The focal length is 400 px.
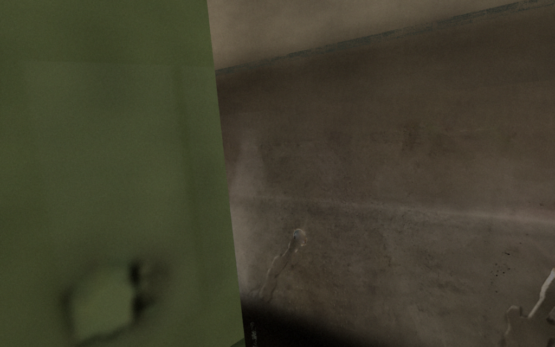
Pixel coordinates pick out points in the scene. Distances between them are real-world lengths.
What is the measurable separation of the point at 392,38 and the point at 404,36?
1.00 inches

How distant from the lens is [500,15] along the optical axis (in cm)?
66.1

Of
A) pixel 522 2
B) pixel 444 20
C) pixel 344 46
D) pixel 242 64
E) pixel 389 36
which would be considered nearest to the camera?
pixel 522 2

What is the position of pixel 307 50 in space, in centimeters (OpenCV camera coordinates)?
(6.9, -28.2, 92.2)

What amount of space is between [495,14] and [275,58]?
1.603 ft

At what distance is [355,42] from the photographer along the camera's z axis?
0.839 metres

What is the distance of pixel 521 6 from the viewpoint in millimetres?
640

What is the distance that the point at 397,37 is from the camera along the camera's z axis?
0.780m

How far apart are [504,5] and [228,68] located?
2.212 ft

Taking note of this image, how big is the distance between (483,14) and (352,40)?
0.831ft

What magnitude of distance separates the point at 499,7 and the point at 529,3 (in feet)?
0.138

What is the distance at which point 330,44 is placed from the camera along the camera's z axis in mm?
879

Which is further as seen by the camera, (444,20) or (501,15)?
(444,20)

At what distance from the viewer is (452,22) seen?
27.98 inches

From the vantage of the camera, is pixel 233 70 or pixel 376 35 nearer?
pixel 376 35

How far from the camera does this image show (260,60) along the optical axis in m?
1.022

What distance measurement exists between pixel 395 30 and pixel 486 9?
0.162m

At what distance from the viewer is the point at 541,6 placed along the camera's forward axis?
24.54 inches

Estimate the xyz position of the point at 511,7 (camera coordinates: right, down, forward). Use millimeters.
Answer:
(377, -267, 649)

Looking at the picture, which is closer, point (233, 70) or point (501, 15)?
point (501, 15)

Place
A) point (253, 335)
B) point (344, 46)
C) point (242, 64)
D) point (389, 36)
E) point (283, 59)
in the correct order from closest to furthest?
point (389, 36), point (344, 46), point (283, 59), point (242, 64), point (253, 335)

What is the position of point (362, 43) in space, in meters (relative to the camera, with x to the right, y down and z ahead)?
(0.175, -0.269, 0.830)

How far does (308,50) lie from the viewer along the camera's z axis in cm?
92.1
